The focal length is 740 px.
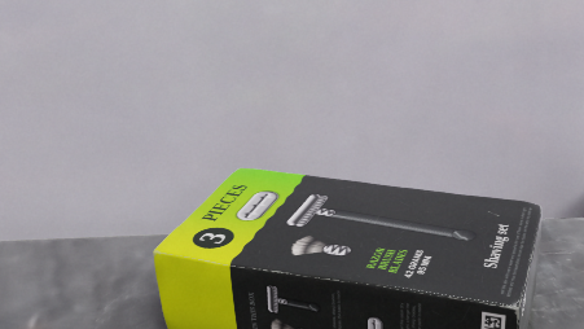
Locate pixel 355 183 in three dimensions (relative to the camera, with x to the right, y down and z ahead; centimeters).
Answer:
(3.6, 1.1, 42.3)

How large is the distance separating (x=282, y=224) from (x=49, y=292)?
0.152 meters

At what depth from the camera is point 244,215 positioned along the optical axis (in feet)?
1.310

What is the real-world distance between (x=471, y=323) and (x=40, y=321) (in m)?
0.237

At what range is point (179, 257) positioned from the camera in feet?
1.206

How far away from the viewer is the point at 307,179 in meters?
0.432

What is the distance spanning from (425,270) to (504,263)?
0.123ft

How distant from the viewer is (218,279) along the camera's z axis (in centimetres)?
36.3

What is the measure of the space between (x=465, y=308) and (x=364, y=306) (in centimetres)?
4.7

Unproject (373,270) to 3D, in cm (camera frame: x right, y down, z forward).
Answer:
(3.8, 4.9, 34.0)

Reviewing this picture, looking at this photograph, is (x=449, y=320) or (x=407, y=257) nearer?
(x=449, y=320)

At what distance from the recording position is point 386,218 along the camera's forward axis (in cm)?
38.4

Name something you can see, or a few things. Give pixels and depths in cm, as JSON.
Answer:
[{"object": "black shaving razor box", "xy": [292, 264], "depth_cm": 35.1}]

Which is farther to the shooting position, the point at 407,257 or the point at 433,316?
the point at 407,257

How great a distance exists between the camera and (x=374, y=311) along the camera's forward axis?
1.101ft

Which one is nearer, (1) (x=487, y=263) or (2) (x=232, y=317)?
(1) (x=487, y=263)

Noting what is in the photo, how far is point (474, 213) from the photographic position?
38.2 centimetres

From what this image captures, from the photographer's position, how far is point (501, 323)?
311 mm
